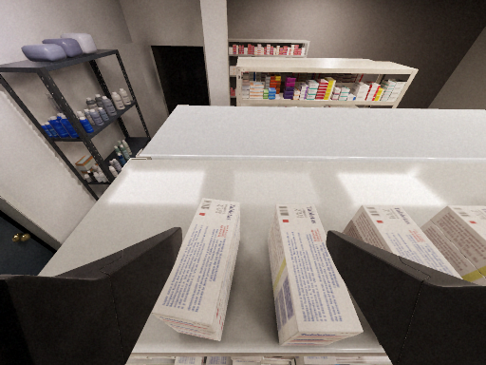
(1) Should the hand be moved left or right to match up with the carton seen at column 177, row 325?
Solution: Left
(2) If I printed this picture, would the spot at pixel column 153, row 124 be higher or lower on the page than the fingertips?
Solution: Higher
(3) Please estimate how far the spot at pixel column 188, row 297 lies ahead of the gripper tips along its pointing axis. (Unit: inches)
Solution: 0.3 inches
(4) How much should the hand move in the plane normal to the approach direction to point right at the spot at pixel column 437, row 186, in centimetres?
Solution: Right by 35.8 centimetres and down by 2.7 centimetres
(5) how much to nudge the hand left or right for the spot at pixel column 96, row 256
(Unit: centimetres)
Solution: Left by 19.5 centimetres
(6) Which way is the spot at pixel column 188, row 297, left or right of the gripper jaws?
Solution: Left
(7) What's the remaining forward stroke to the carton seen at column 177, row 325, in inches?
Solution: 0.5 inches
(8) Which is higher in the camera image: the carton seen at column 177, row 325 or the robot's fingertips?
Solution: The robot's fingertips
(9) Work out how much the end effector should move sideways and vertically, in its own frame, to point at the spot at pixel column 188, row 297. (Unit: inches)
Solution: Left by 1.8 inches and down by 2.1 inches
